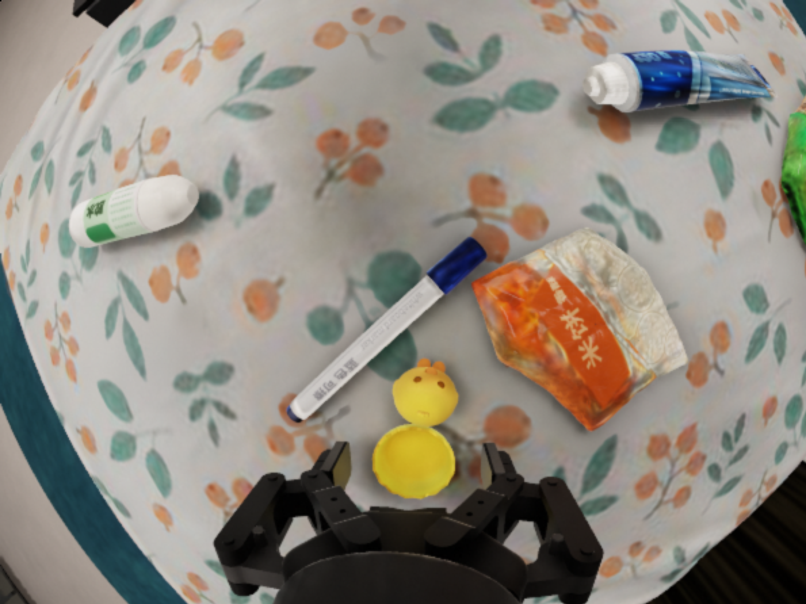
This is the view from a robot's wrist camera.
the spot at (687,192) lateral offset relative to the gripper (centimetres; positive means left) ... -18.1
the spot at (772,447) lateral offset relative to the gripper (centimetres; positive means left) ... -31.7
the spot at (701,161) lateral offset relative to the gripper (centimetres; positive means left) ... -19.7
lateral and vertical end effector move to the yellow scalloped bowl (centimetres; use signs: + is left and down) ... [-0.1, +1.2]
end effector to the yellow scalloped bowl axial (centimetres) ... 1.3
